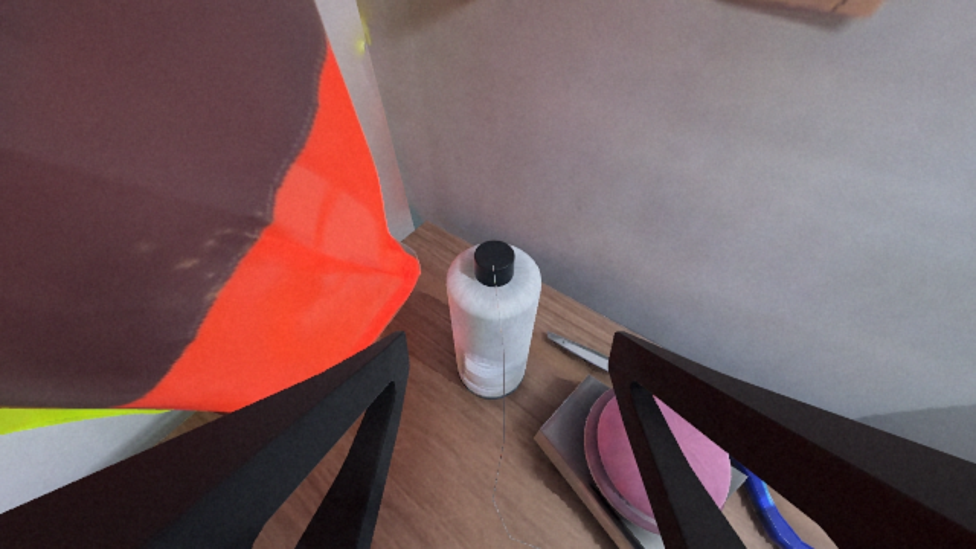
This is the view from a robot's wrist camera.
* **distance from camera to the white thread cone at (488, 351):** 15.9 cm
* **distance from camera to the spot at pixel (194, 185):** 8.4 cm
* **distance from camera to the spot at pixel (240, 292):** 11.1 cm
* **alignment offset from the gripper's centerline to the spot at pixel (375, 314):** 6.9 cm to the left; 3.4 cm down
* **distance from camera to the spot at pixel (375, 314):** 17.4 cm
